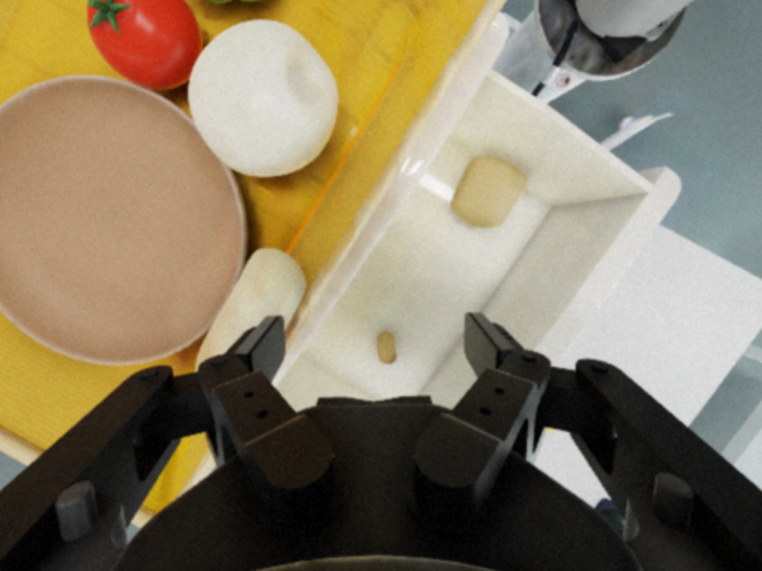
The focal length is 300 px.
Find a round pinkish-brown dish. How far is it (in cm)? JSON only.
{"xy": [70, 261], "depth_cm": 23.3}
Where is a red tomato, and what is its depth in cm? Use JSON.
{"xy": [136, 6], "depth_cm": 16.5}
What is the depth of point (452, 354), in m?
0.399
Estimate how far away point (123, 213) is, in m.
0.227
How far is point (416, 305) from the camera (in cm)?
40.1
